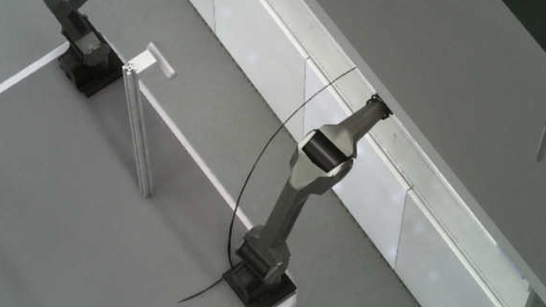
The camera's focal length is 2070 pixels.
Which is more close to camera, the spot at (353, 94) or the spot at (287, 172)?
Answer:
the spot at (353, 94)
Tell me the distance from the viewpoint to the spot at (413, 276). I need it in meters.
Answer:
4.74 meters
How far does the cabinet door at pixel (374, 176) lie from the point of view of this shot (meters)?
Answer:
4.56 meters
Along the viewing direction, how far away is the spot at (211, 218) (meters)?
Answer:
4.22 meters
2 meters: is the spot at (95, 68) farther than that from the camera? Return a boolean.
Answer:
true
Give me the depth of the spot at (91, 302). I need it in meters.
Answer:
4.15 meters
